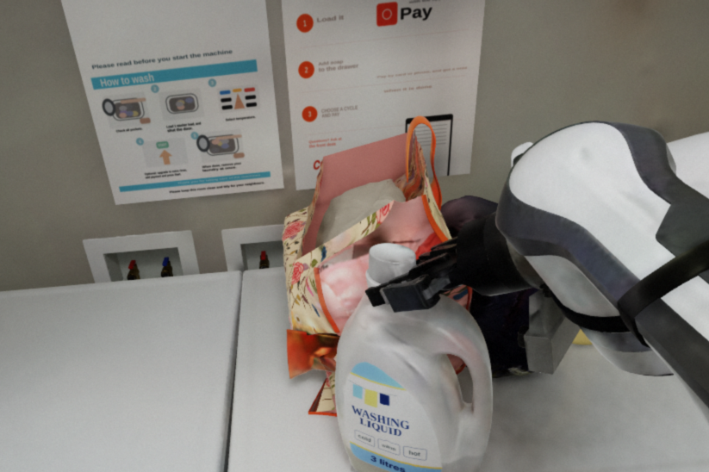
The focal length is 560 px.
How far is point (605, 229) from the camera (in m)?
0.28
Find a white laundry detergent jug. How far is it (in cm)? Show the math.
Location: (416, 432)
Endpoints: (335, 390), (492, 392)
Span in the image = √((492 − 335)² + (392 − 390)²) = 157 px
True span ≈ 18.0 cm
Depth = focal length × true span ÷ span in the image = 560 × 18.0 ÷ 157 = 64.2 cm
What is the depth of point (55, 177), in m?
1.30
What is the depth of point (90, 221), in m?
1.36
